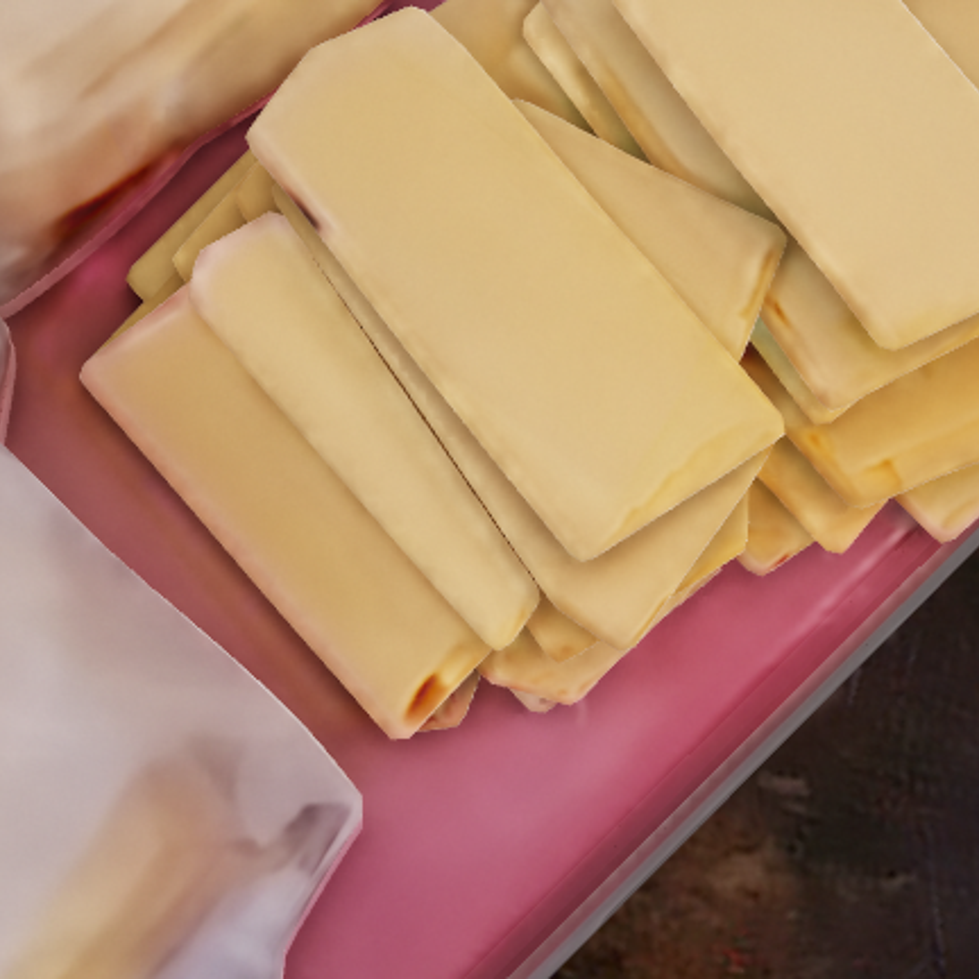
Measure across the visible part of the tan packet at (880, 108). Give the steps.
True span ≈ 11.6 cm
Edges: (764, 201), (947, 55)
Span in pixels = √((947 − 764)² + (201 − 55)²) = 234 px
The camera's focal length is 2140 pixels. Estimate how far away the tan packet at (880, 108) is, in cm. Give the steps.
Distance = focal length × true span / span in pixels = 2140 × 11.6 / 234 = 106.1 cm
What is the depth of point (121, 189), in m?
1.114
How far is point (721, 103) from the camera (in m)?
1.008
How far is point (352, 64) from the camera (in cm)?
106.1
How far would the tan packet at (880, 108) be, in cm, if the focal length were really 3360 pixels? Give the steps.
Distance = focal length × true span / span in pixels = 3360 × 11.6 / 234 = 166.6 cm
